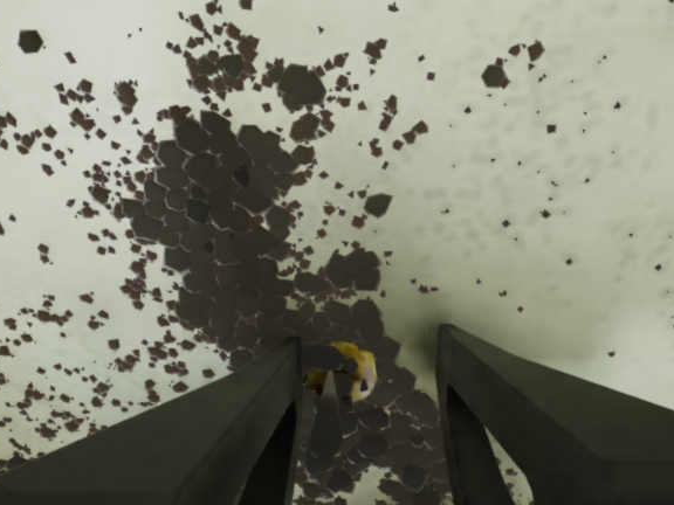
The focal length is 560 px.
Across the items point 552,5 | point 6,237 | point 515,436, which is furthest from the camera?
point 6,237

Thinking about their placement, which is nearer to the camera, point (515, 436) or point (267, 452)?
point (515, 436)

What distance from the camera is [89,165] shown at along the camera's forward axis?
110 mm

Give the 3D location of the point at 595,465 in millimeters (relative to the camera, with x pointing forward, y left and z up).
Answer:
(48, -23, -19)

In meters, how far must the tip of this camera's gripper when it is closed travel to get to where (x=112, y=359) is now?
0.06

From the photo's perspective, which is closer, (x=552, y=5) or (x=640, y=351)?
(x=552, y=5)

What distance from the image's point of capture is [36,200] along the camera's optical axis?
0.371 feet

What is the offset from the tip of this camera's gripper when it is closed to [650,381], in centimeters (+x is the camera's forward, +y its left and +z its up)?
(0.1, -6.5, -0.7)

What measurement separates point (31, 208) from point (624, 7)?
11.8cm

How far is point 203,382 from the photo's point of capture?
130 millimetres

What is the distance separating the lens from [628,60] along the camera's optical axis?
9.9 cm

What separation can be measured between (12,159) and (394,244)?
0.251ft

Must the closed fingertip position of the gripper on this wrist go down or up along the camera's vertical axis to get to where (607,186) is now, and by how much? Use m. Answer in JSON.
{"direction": "up", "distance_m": 0.036}

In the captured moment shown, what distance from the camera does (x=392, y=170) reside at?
108 mm

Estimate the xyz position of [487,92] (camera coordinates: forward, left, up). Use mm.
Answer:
(102, -28, 30)

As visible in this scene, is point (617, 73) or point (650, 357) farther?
point (650, 357)

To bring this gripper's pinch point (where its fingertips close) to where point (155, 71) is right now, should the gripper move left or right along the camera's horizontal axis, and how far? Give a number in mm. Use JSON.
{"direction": "left", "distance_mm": 41}

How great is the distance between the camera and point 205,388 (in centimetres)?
8.1

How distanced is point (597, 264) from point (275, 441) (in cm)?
7.5

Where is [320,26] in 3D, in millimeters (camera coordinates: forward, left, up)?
(99, 3, 40)

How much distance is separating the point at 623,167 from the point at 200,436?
0.301ft

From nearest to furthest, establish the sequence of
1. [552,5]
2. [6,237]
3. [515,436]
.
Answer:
1. [515,436]
2. [552,5]
3. [6,237]

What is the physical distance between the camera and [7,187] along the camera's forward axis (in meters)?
0.11

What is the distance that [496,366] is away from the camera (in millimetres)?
81

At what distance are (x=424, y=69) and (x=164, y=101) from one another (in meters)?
0.05

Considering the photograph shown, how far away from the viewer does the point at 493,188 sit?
0.359 ft

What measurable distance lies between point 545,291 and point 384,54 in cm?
6.0
